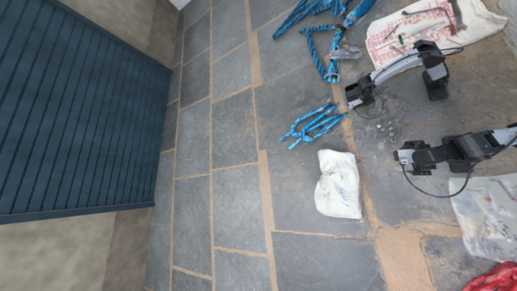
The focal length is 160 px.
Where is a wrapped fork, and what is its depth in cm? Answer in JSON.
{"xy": [319, 109], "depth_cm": 120.8}
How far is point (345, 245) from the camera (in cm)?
102.6
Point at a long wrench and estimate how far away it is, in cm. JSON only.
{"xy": [461, 25], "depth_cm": 93.9}
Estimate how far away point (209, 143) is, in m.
1.90
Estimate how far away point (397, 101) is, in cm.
103.3
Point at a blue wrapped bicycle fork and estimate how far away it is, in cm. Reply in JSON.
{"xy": [302, 135], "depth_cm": 124.6}
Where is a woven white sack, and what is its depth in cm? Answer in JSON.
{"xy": [335, 186], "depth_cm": 100.4}
